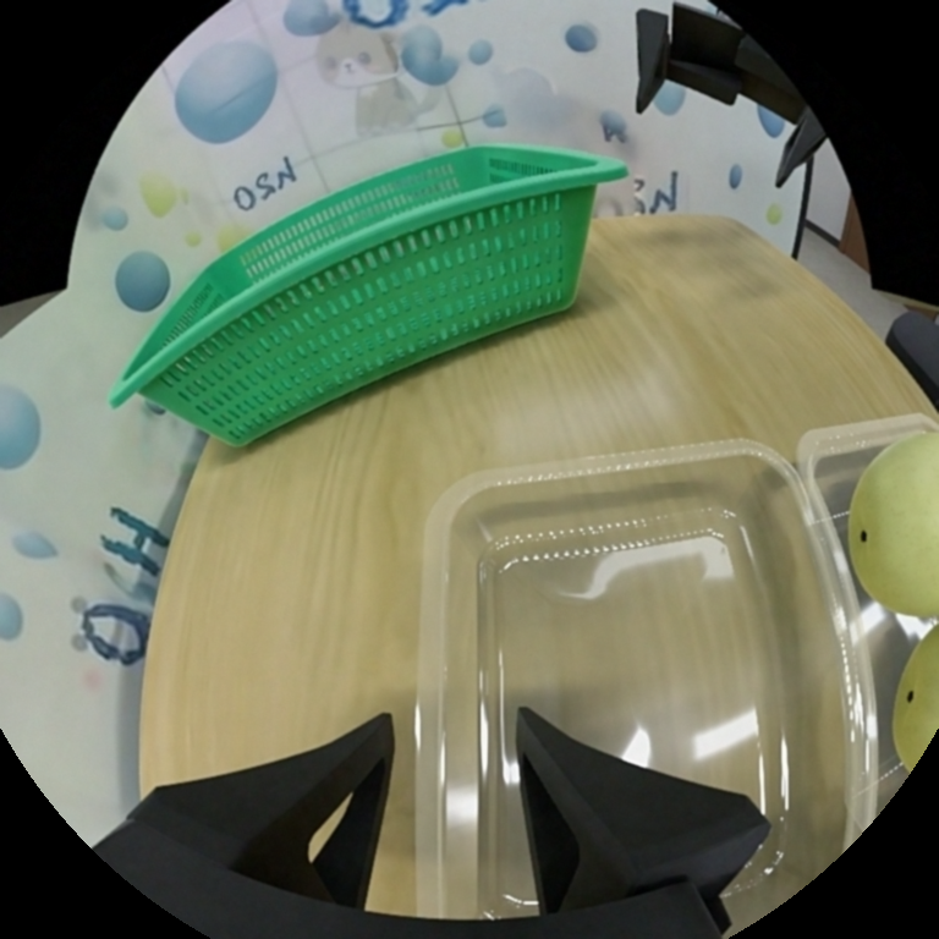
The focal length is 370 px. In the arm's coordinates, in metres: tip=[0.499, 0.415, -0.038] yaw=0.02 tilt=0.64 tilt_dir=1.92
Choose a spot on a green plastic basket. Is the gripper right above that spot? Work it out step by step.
Green plastic basket: pixel (410, 327)
Going straight down, the gripper lands at: (478, 720)
Gap right in the image ≈ -0.030 m
Gap up in the image ≈ 0.197 m
Image right, in the arm's axes = (cos(yaw), sin(yaw)) = (cos(0.02), sin(0.02)) = (1.000, 0.020)
Image up, in the arm's axes = (-sin(yaw), cos(yaw)) = (-0.020, 1.000)
Move = gap right × image right + gap up × image up = -0.030 × (1.000, 0.020) + 0.197 × (-0.020, 1.000) = (-0.034, 0.196) m
Target = tip + move = (0.499, 0.415) + (-0.034, 0.196) = (0.465, 0.611) m
Length of the move = √((-0.034)² + 0.196²) = 0.199 m
Lined up (within 0.02 m)? 0.199 ≥ 0.02, so no
